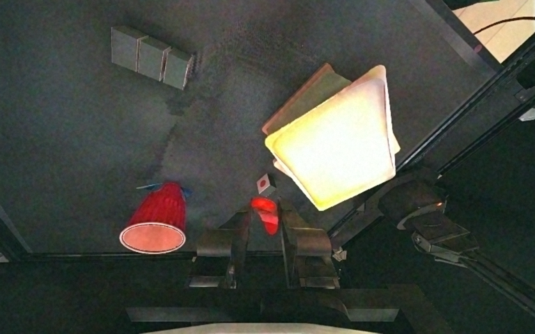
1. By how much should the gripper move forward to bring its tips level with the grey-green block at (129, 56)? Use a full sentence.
In the pointing direction, the distance still to close between the jaws and the grey-green block at (129, 56) is 7.2 centimetres.
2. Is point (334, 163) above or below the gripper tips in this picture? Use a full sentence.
In the picture, point (334, 163) is above the gripper tips.
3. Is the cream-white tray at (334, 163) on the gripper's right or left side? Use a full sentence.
The cream-white tray at (334, 163) lies to the gripper's right.
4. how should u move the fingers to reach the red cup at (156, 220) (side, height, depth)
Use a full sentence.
To land the fingertips on the red cup at (156, 220), translate the gripper 17.9 centimetres left, 8.5 centimetres down and 8.4 centimetres forward.
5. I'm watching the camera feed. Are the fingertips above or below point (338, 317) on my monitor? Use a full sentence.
The fingertips appear above point (338, 317) in the picture.
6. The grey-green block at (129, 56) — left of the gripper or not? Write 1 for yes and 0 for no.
1
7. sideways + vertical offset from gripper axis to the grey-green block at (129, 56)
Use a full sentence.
Aligning the claw with the grey-green block at (129, 56) in the gripper's own frame takes 15.2 centimetres left and 14.3 centimetres up.
